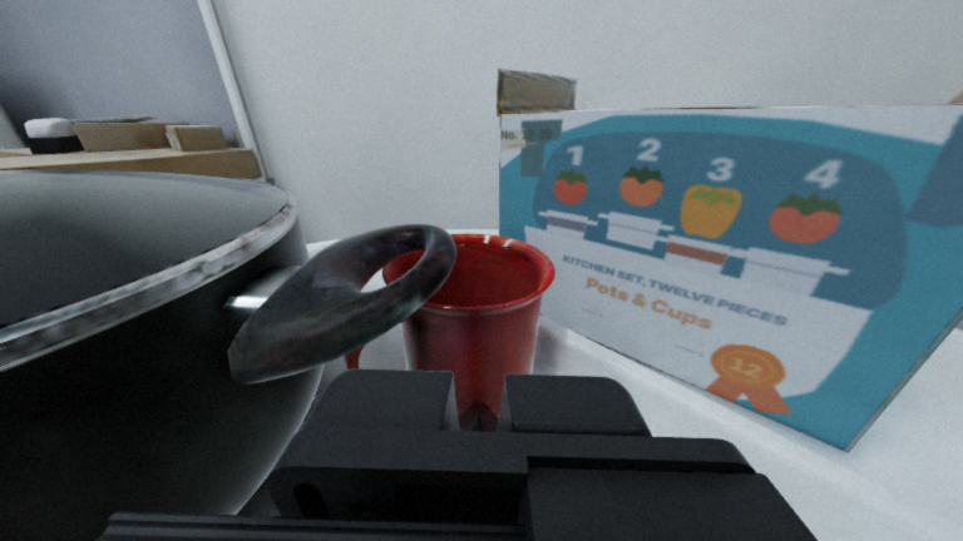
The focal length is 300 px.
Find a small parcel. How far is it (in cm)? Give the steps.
Position in the image: (187, 138)
Opposite edges: (168, 138), (224, 138)
Span in the image = 224 - 168 = 56 px
Real span: about 14.8 cm
Distance = focal length * real span / span in the image = 300 * 14.8 / 56 = 79.3 cm
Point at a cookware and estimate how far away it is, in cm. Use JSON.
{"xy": [154, 241], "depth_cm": 8.9}
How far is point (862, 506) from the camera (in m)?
0.111
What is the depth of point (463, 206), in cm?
70.1
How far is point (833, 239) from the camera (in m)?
0.132
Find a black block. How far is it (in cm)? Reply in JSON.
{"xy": [55, 142], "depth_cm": 64.8}
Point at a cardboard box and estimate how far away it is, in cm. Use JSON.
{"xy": [133, 139], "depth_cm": 74.7}
